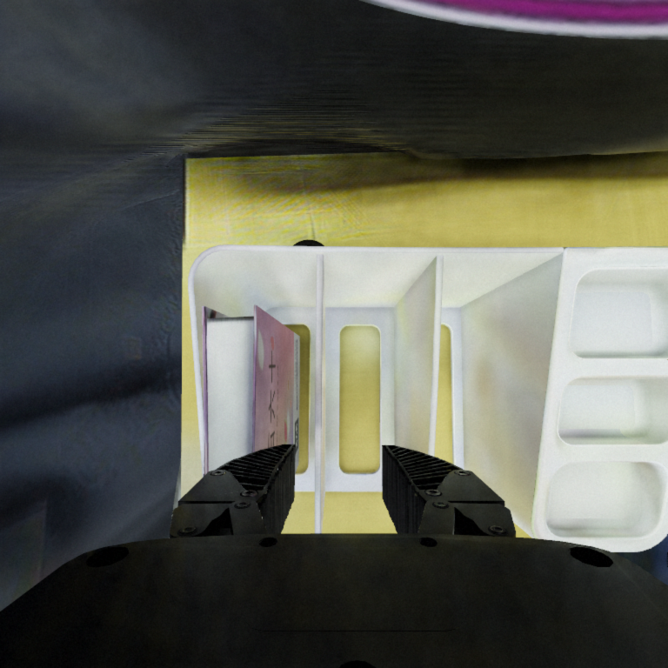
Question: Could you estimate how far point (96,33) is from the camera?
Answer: 144 millimetres.

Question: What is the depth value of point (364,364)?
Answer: 415 millimetres.

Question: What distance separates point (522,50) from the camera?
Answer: 157 millimetres.

